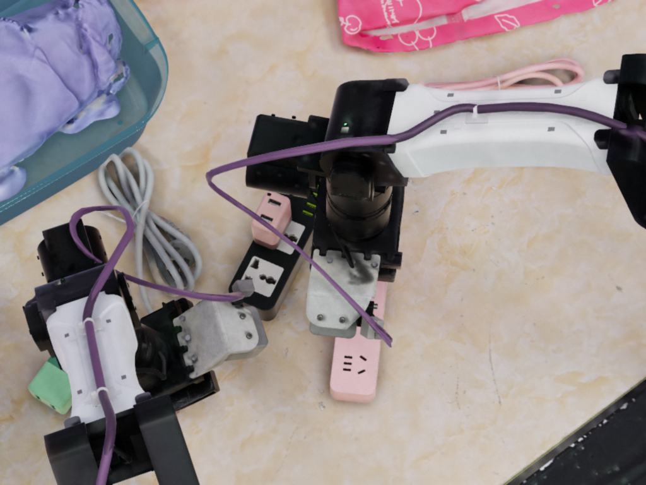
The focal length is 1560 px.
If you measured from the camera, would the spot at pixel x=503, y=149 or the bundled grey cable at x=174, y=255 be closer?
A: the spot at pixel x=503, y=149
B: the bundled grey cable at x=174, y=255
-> A: the spot at pixel x=503, y=149
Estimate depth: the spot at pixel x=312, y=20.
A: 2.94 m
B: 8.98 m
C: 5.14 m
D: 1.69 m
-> D: 1.69 m
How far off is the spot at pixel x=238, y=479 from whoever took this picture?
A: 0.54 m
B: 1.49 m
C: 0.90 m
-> B: 1.49 m
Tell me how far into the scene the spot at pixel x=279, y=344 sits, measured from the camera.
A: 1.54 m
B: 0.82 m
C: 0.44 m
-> A: 1.54 m
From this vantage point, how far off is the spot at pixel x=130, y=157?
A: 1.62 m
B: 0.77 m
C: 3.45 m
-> A: 1.62 m
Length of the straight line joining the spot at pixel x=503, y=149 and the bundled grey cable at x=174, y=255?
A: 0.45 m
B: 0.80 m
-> A: 0.45 m
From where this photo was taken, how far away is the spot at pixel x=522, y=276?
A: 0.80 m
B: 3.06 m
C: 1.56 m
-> C: 1.56 m
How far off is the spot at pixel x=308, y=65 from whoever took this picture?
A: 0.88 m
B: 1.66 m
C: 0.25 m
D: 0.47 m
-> B: 1.66 m
